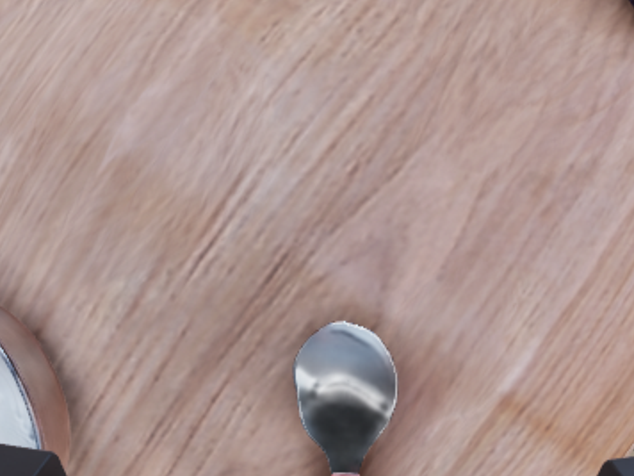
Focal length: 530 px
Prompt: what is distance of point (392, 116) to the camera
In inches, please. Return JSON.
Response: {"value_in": 6.4}

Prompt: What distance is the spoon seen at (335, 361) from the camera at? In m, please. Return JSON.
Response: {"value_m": 0.158}

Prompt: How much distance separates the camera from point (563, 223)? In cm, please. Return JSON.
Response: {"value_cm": 15.7}

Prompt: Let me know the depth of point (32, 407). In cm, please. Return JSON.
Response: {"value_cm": 13.8}

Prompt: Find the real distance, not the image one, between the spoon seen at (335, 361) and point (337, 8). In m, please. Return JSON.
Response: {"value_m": 0.114}

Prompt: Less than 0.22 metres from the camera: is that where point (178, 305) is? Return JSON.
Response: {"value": true}

